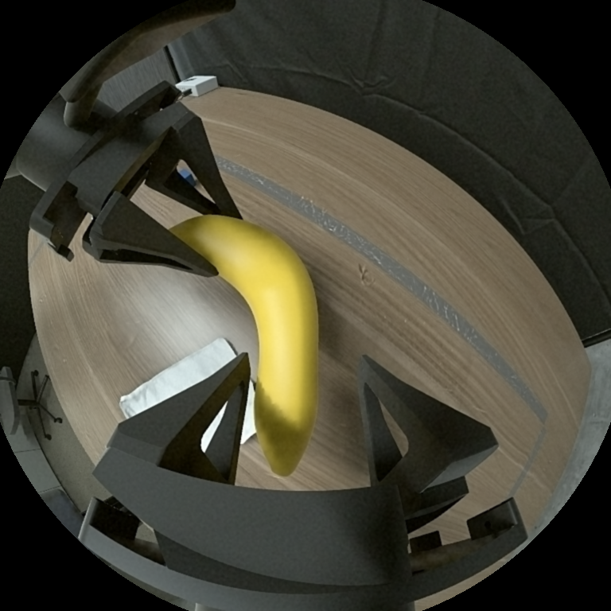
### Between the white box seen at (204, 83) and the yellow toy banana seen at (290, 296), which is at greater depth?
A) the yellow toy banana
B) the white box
B

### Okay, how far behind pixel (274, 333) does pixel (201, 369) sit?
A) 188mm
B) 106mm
B

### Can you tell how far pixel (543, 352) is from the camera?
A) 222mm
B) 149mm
A

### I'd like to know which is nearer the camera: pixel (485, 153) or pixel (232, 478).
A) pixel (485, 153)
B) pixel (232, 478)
B

